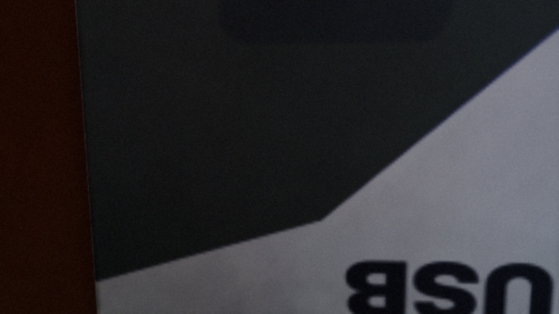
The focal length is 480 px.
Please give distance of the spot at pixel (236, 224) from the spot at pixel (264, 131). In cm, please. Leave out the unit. 1.6
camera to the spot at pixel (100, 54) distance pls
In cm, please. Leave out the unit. 7.5
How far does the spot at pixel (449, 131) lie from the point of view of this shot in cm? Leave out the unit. 7.2
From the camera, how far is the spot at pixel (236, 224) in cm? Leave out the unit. 7.7
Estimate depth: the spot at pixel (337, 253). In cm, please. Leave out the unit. 7.6
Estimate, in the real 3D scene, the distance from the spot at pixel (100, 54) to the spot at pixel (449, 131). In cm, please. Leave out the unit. 5.5
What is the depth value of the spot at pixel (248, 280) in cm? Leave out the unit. 7.8
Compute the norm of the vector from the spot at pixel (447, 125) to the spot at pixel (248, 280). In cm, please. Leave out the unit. 4.0
